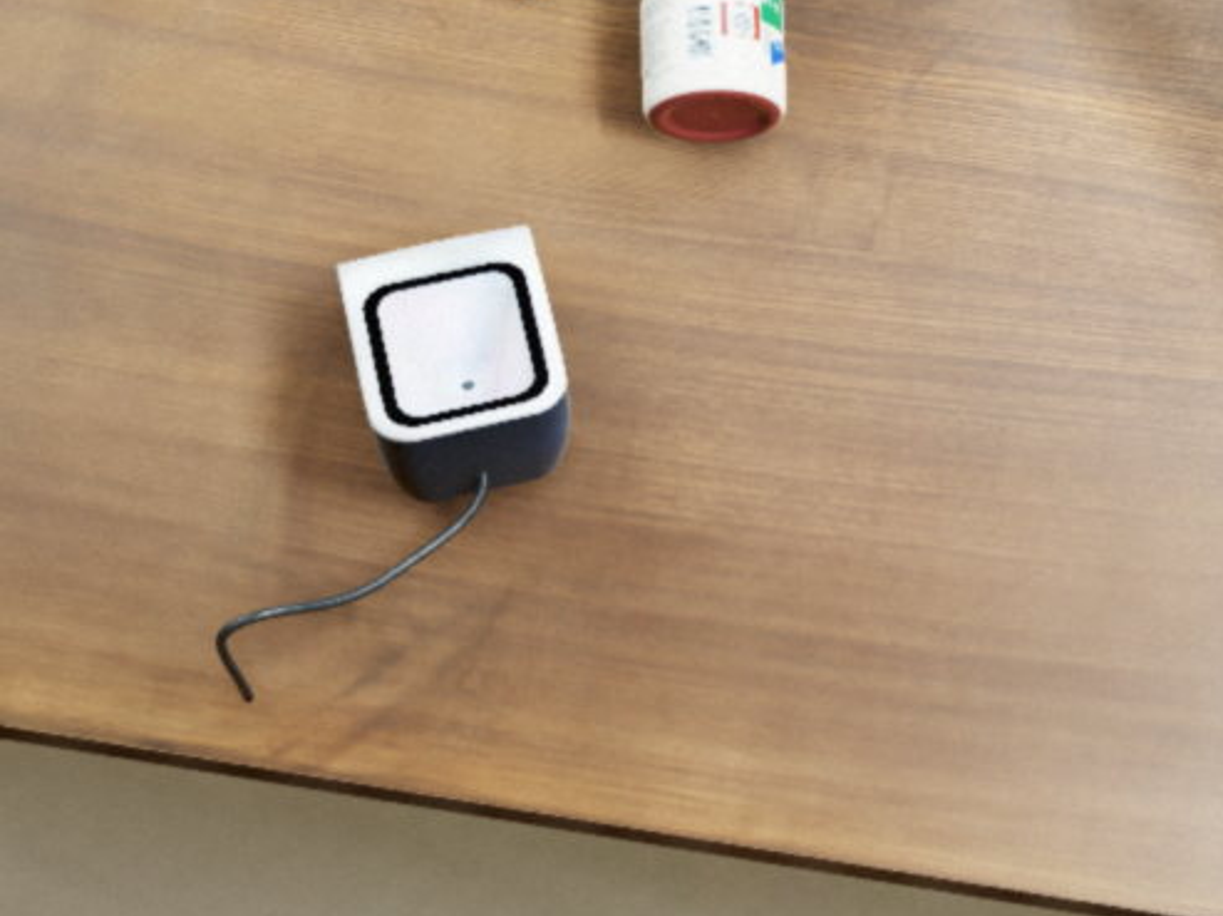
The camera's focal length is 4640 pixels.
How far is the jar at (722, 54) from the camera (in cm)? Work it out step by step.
True span ≈ 6.4 cm
Opposite edges: (642, 57), (783, 52)
Apparent span = √((783 - 642)² + (57 - 52)²) = 141 px
Distance from the camera = focal length × true span / apparent span = 4640 × 6.4 / 141 = 210.6 cm
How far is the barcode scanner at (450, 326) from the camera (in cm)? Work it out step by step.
True span ≈ 10.6 cm
Opposite edges: (432, 243), (483, 471)
Apparent span = √((483 - 432)² + (471 - 243)²) = 234 px
Distance from the camera = focal length × true span / apparent span = 4640 × 10.6 / 234 = 210.2 cm
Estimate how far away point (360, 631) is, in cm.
206.3
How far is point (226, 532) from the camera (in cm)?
207.8
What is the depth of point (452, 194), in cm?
214.4
